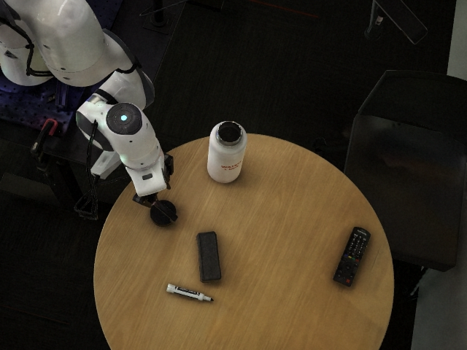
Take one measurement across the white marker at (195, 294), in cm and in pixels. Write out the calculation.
True span ≈ 11.9 cm
Endpoints: (167, 287), (213, 299)
Span in the image = √((213 − 167)² + (299 − 287)²) = 48 px
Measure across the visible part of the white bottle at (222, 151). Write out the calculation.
True span ≈ 8.9 cm
Endpoints: (208, 149), (244, 154)
Span in the image = √((244 − 208)² + (154 − 149)²) = 36 px
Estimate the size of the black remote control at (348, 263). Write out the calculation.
True span ≈ 16.2 cm
Endpoints: (340, 284), (363, 228)
Span in the image = √((363 − 340)² + (284 − 228)²) = 61 px
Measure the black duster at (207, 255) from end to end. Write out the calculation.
True span ≈ 12.7 cm
Endpoints: (205, 232), (211, 282)
Span in the image = √((211 − 205)² + (282 − 232)²) = 50 px
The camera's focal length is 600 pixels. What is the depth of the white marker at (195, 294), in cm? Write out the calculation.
Distance from the camera = focal length × true span / span in the image = 600 × 11.9 / 48 = 148.8 cm
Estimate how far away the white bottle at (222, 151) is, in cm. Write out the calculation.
Distance from the camera = focal length × true span / span in the image = 600 × 8.9 / 36 = 148.3 cm
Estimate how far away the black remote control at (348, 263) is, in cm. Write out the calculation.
Distance from the camera = focal length × true span / span in the image = 600 × 16.2 / 61 = 159.3 cm
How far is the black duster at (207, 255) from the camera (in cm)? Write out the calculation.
Distance from the camera = focal length × true span / span in the image = 600 × 12.7 / 50 = 152.4 cm
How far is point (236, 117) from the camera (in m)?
2.46
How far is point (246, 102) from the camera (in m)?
2.49
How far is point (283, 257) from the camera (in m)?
1.55
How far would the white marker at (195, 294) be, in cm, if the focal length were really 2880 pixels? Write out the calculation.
Distance from the camera = focal length × true span / span in the image = 2880 × 11.9 / 48 = 714.0 cm
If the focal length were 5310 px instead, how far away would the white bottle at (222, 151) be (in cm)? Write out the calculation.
Distance from the camera = focal length × true span / span in the image = 5310 × 8.9 / 36 = 1312.8 cm
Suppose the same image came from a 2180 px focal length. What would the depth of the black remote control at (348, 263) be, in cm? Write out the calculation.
Distance from the camera = focal length × true span / span in the image = 2180 × 16.2 / 61 = 579.0 cm
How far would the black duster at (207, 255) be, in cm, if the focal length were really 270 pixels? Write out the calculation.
Distance from the camera = focal length × true span / span in the image = 270 × 12.7 / 50 = 68.6 cm
